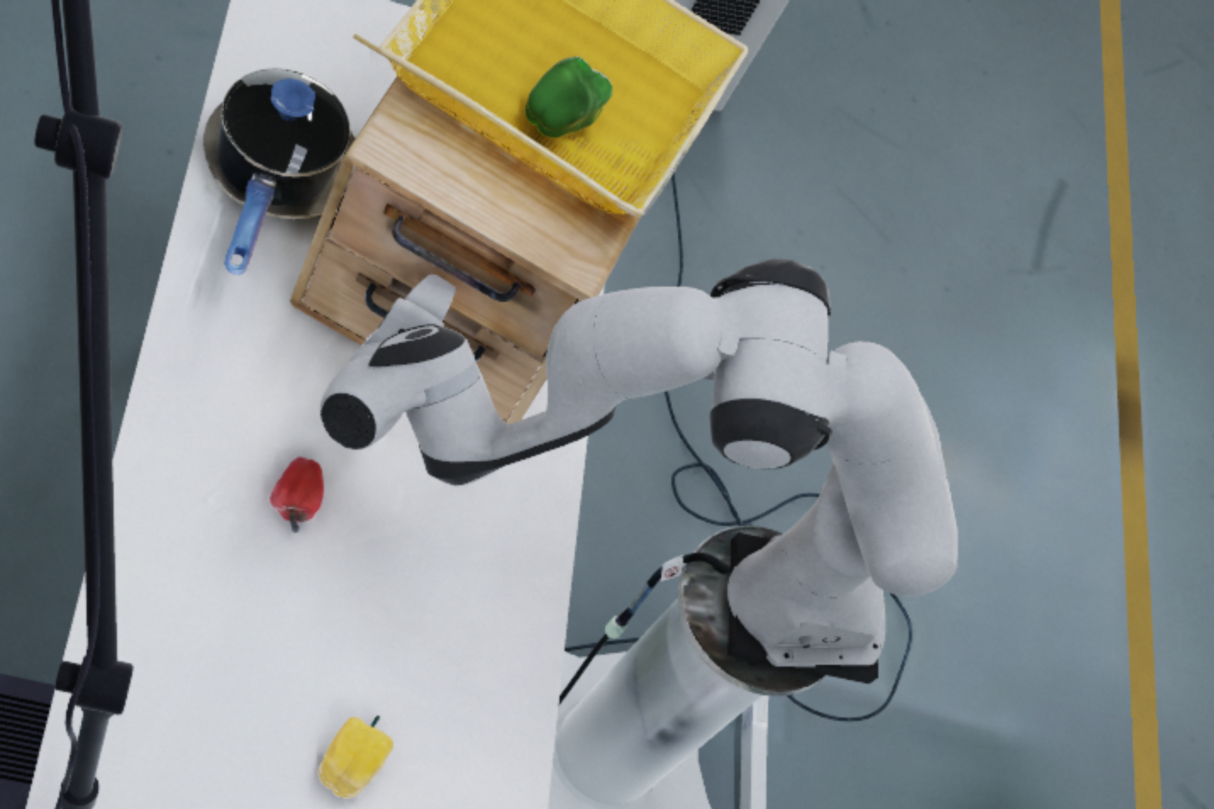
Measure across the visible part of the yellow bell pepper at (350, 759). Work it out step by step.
Physical size ≈ 8.9 cm
Edge pixels: (327, 788), (376, 729)
Size in pixels = √((376 − 327)² + (788 − 729)²) = 77 px
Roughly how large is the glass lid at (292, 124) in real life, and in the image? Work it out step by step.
Physical size ≈ 17.4 cm
Edge pixels: (223, 101), (349, 143)
Size in pixels = √((349 − 223)² + (143 − 101)²) = 133 px
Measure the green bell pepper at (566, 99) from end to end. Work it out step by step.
Physical size ≈ 9.7 cm
Edge pixels: (537, 129), (595, 71)
Size in pixels = √((595 − 537)² + (129 − 71)²) = 82 px
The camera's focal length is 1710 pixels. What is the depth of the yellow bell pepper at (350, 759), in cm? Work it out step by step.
Distance from the camera = focal length × physical size ÷ size in pixels = 1710 × 8.9 ÷ 77 = 197.6 cm
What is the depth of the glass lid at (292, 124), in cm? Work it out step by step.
Distance from the camera = focal length × physical size ÷ size in pixels = 1710 × 17.4 ÷ 133 = 223.7 cm
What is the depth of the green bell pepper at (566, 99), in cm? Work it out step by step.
Distance from the camera = focal length × physical size ÷ size in pixels = 1710 × 9.7 ÷ 82 = 202.3 cm
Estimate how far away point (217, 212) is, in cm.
230.5
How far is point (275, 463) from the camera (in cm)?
216.8
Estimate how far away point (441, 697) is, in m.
2.094
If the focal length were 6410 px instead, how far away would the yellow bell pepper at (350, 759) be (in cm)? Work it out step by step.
Distance from the camera = focal length × physical size ÷ size in pixels = 6410 × 8.9 ÷ 77 = 740.9 cm
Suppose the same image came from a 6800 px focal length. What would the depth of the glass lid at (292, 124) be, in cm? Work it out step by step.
Distance from the camera = focal length × physical size ÷ size in pixels = 6800 × 17.4 ÷ 133 = 889.6 cm
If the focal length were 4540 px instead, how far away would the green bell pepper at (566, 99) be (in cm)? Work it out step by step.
Distance from the camera = focal length × physical size ÷ size in pixels = 4540 × 9.7 ÷ 82 = 537.0 cm
